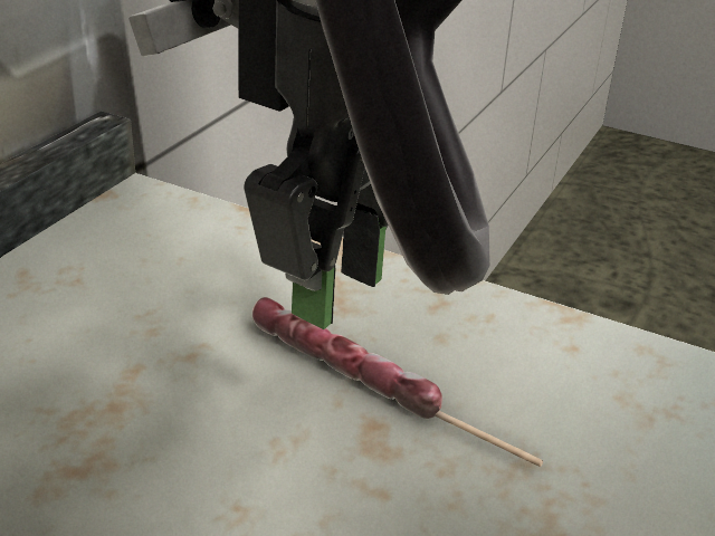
Question: What is the depth separation between the surface at (x=384, y=40) and the surface at (x=332, y=270), the farther of the two? Tell me briefly.
Answer: Approximately 268 mm.

Question: What is the depth separation between the surface at (x=394, y=57) and the surface at (x=363, y=219), the farther of the two? Tell me briefly.
Answer: Approximately 300 mm.

Question: What is the depth separation between the surface at (x=448, y=172) and the surface at (x=353, y=238), the farther of the two? Tell me briefly.
Answer: Approximately 163 mm.

Question: What is the depth separation between the surface at (x=466, y=226) and the meat skewer at (x=341, y=352), the farther of the two? Tell me briefly.
Answer: Approximately 320 mm.

Question: Length of the straight line joining the meat skewer at (x=341, y=352) and the surface at (x=332, y=270)? Tell me briefly.
Answer: Approximately 113 mm.

